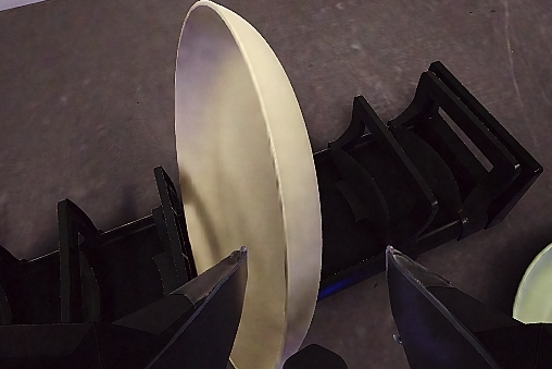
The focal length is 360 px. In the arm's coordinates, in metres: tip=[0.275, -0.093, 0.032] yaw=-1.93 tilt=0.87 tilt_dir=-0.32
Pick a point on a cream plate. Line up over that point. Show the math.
Cream plate: pixel (227, 172)
Where the gripper would land: (317, 265)
Error right in the picture ~ -0.066 m
Error up in the picture ~ 0.093 m
Picture right, in the arm's axes = (cos(yaw), sin(yaw)) = (cos(-1.93), sin(-1.93)) = (-0.352, -0.936)
Picture up, in the arm's axes = (-sin(yaw), cos(yaw)) = (0.936, -0.352)
Move = error right * picture right + error up * picture up = -0.066 * (-0.352, -0.936) + 0.093 * (0.936, -0.352) = (0.110, 0.029) m
Goal = tip + move = (0.275, -0.093) + (0.110, 0.029) = (0.385, -0.064) m
Distance to move = sqrt(0.110**2 + 0.029**2) = 0.114 m
Lined up to begin with (within 0.02 m)? 0.114 >= 0.02, so no
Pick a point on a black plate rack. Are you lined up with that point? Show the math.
Black plate rack: pixel (394, 201)
Where the gripper would land: (317, 265)
Error right in the picture ~ 0.057 m
Error up in the picture ~ 0.095 m
Picture right, in the arm's axes = (cos(yaw), sin(yaw)) = (cos(-1.93), sin(-1.93)) = (-0.352, -0.936)
Picture up, in the arm's axes = (-sin(yaw), cos(yaw)) = (0.936, -0.352)
Move = error right * picture right + error up * picture up = 0.057 * (-0.352, -0.936) + 0.095 * (0.936, -0.352) = (0.069, -0.087) m
Goal = tip + move = (0.275, -0.093) + (0.069, -0.087) = (0.344, -0.180) m
Distance to move = sqrt(0.069**2 + (-0.087)**2) = 0.111 m
Lined up (within 0.02 m)? 0.111 >= 0.02, so no
